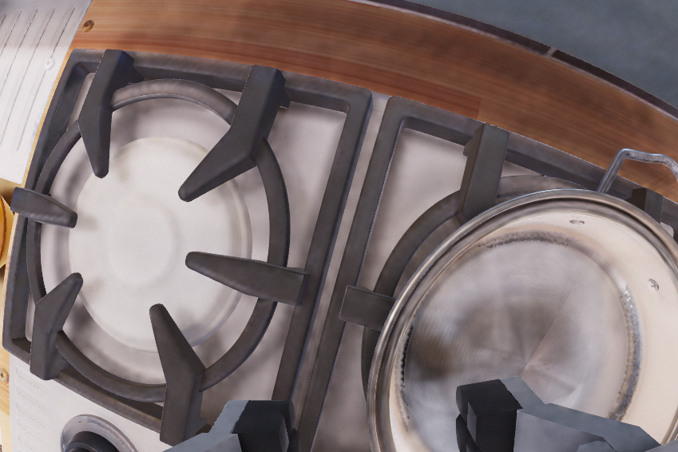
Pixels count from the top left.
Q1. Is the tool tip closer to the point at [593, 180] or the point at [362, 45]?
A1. the point at [593, 180]

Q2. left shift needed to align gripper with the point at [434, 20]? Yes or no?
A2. no

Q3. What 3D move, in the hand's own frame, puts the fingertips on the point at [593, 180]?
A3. right 7.9 cm, then up 6.0 cm, then forward 4.2 cm

